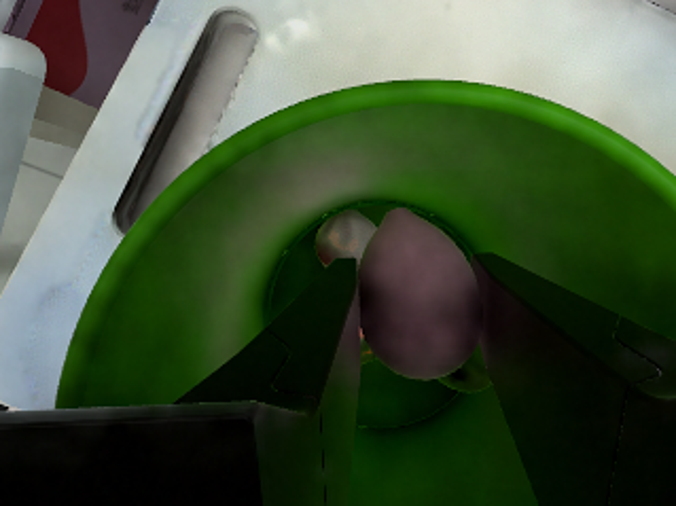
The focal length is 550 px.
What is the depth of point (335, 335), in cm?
7.1
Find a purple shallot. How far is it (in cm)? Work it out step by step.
Pixel: (403, 324)
Edges: (420, 218), (420, 378)
Span in the image = 378 − 218 = 160 px
Actual span ≈ 2.8 cm
Distance = focal length × actual span / span in the image = 550 × 2.8 / 160 = 9.6 cm
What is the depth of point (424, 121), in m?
0.085
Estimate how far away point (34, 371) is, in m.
0.179
